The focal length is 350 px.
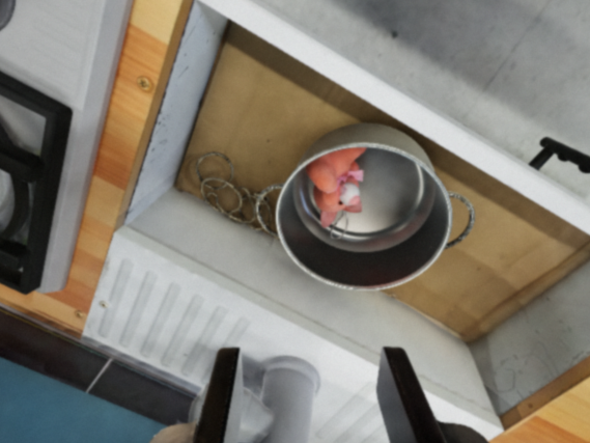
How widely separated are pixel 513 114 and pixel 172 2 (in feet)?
2.378

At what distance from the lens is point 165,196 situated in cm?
30.1

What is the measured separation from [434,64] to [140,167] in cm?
63.7

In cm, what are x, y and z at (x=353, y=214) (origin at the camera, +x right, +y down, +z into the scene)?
(5.0, -0.6, 30.9)

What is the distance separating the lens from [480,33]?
651mm

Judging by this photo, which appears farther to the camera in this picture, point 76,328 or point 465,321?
point 465,321

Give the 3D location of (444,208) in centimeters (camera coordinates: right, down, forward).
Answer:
(9.9, -0.9, 23.8)

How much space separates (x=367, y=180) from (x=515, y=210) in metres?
0.117

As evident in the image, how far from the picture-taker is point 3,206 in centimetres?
21.7

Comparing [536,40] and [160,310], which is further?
[536,40]

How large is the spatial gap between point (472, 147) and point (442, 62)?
0.574m

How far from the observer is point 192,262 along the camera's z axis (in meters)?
0.248

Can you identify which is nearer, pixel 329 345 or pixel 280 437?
pixel 280 437

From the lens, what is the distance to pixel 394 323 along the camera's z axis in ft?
1.055

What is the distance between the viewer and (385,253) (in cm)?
29.9

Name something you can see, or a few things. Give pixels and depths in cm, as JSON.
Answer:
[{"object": "silver metal pot", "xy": [419, 226], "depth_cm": 28.9}, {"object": "pink doll", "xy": [333, 173], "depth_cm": 23.7}, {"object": "black bar handle", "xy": [566, 155], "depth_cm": 44.5}]

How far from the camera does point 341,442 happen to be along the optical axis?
0.304 meters

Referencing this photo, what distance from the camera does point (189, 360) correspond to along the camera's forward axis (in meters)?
0.281
